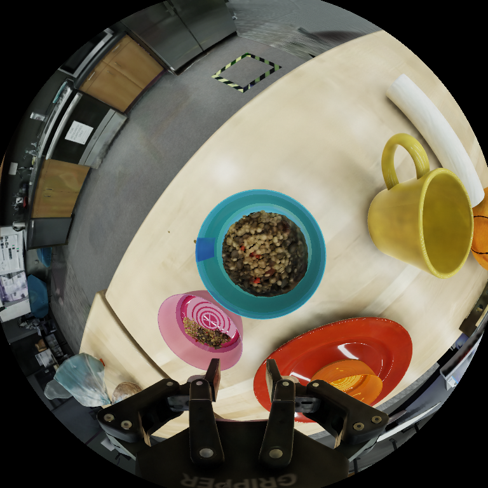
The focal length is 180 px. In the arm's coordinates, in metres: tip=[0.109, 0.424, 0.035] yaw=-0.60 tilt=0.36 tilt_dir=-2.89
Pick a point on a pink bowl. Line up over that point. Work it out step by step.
Pink bowl: pixel (178, 338)
Where the gripper would land: (260, 317)
Error right in the image ≈ -0.116 m
Error up in the image ≈ -0.045 m
Image right, in the arm's axes = (cos(yaw), sin(yaw)) = (cos(-0.60), sin(-0.60)) = (0.825, -0.565)
Image up, in the arm's axes = (-sin(yaw), cos(yaw)) = (0.565, 0.825)
Move = error right × image right + error up × image up = -0.116 × (0.825, -0.565) + (-0.045) × (0.565, 0.825) = (-0.121, 0.028) m
Goal = tip + move = (0.109, 0.424) + (-0.121, 0.028) = (-0.012, 0.452) m
Distance to move = √((-0.121)² + 0.028²) = 0.124 m
Lined up already (within 0.02 m)? 0.124 ≥ 0.02, so no
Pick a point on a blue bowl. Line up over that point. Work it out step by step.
Blue bowl: pixel (239, 208)
Where the gripper would land: (260, 317)
Error right in the image ≈ -0.021 m
Error up in the image ≈ 0.136 m
Image right, in the arm's axes = (cos(yaw), sin(yaw)) = (cos(-0.60), sin(-0.60)) = (0.825, -0.565)
Image up, in the arm's axes = (-sin(yaw), cos(yaw)) = (0.565, 0.825)
Move = error right × image right + error up × image up = -0.021 × (0.825, -0.565) + 0.136 × (0.565, 0.825) = (0.060, 0.124) m
Goal = tip + move = (0.109, 0.424) + (0.060, 0.124) = (0.169, 0.548) m
Distance to move = √(0.060² + 0.124²) = 0.138 m
Lined up already (within 0.02 m)? 0.138 ≥ 0.02, so no
